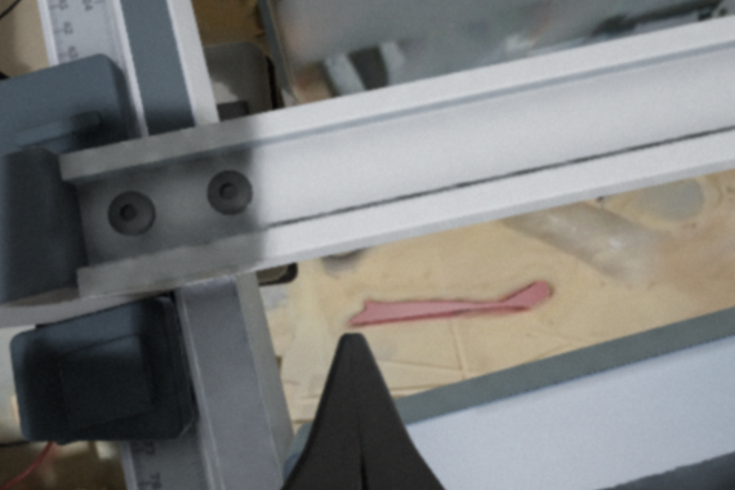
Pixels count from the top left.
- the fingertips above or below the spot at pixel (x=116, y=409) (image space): above
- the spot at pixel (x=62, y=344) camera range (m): 0.15
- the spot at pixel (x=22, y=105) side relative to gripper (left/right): left
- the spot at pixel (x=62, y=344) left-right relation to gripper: left
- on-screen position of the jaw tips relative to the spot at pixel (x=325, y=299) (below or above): below
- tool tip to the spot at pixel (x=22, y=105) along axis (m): 0.08
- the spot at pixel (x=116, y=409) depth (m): 0.14
